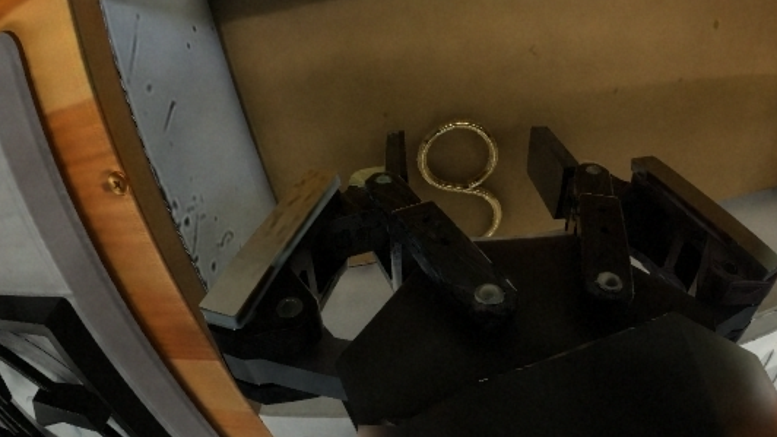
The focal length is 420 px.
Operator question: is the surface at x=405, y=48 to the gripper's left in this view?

yes

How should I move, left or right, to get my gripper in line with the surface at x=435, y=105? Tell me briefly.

Easy: left.

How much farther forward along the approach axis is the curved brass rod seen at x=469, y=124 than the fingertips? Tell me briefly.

Close to 0.7 centimetres.

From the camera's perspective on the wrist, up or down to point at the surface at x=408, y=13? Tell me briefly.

Up, as the camera sees it.

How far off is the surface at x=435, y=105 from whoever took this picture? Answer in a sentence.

I'd say 17.4 centimetres.

